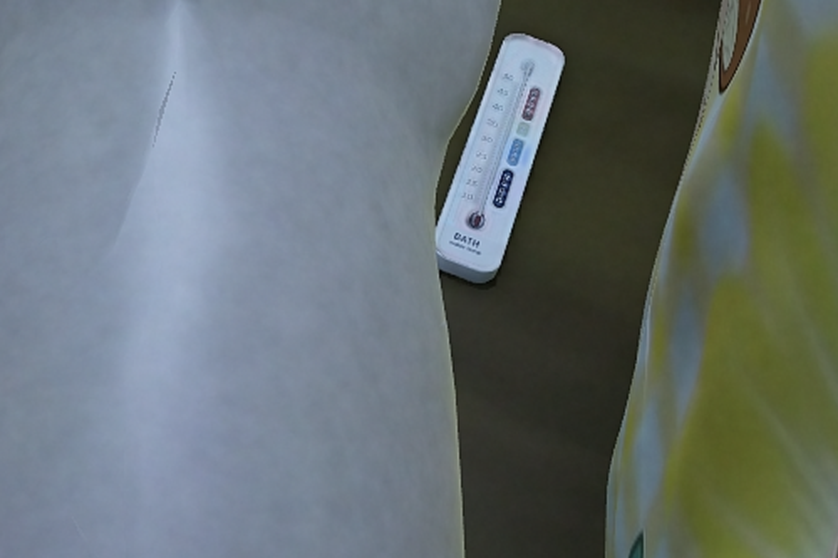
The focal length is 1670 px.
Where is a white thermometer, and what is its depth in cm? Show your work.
Position in the image: (475, 248)
Endpoints: (466, 147), (530, 169)
Apparent size = sqrt((530 - 466)^2 + (169 - 147)^2) = 68 px
True size: about 2.9 cm
Distance = focal length * true size / apparent size = 1670 * 2.9 / 68 = 71.2 cm
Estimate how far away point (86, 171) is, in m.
0.26
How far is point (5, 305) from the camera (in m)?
0.24
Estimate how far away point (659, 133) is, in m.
0.76
